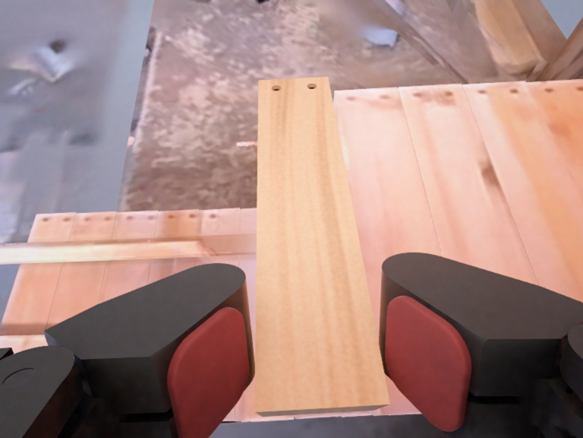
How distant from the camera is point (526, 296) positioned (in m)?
0.102

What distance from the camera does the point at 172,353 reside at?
92 mm

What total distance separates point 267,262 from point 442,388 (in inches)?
2.90

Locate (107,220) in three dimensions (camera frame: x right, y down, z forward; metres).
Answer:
(-0.180, 0.001, 0.360)

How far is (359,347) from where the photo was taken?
124mm

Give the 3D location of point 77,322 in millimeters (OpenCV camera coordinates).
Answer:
(-59, 28, 101)

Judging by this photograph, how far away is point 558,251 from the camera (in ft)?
0.588

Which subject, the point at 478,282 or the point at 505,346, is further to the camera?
the point at 478,282

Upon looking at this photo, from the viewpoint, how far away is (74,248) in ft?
1.111

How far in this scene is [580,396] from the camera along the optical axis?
0.078 m

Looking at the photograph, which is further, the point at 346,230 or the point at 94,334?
the point at 346,230

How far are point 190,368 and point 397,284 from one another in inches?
2.51

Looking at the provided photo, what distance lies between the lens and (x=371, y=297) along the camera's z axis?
0.171m

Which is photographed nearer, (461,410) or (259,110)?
(461,410)

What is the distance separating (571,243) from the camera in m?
0.181

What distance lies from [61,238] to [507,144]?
378 mm

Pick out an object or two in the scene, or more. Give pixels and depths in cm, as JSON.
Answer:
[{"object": "light wooden plank", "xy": [313, 261], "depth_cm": 14.5}]

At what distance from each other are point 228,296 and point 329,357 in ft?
0.134
